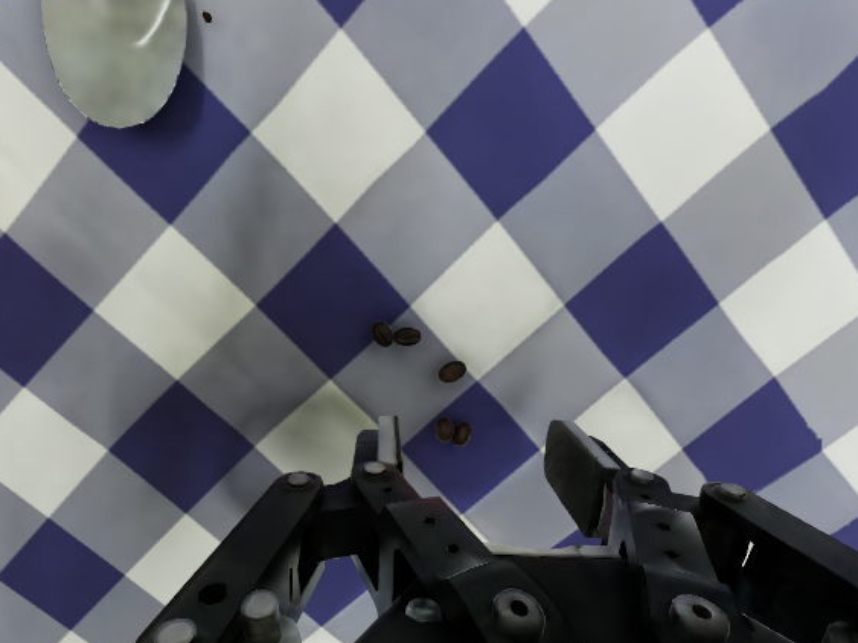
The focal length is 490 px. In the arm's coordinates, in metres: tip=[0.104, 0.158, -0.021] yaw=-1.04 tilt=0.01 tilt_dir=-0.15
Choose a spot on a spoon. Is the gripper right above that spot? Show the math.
Spoon: pixel (87, 32)
Where the gripper would land: (456, 412)
Gap right in the picture: about -0.122 m
Gap up in the picture: about 0.124 m
Picture right, in the arm's axes = (cos(yaw), sin(yaw)) = (cos(-1.04), sin(-1.04)) = (0.506, -0.862)
Picture up, in the arm's axes = (-sin(yaw), cos(yaw)) = (0.862, 0.506)
Move = gap right * picture right + gap up * picture up = -0.122 * (0.506, -0.862) + 0.124 * (0.862, 0.506) = (0.045, 0.168) m
New position = tip + move = (0.104, 0.158) + (0.045, 0.168) = (0.149, 0.326) m
Distance to move = sqrt(0.045^2 + 0.168^2) = 0.174 m
Lined up (within 0.02 m)? 0.174 >= 0.02, so no
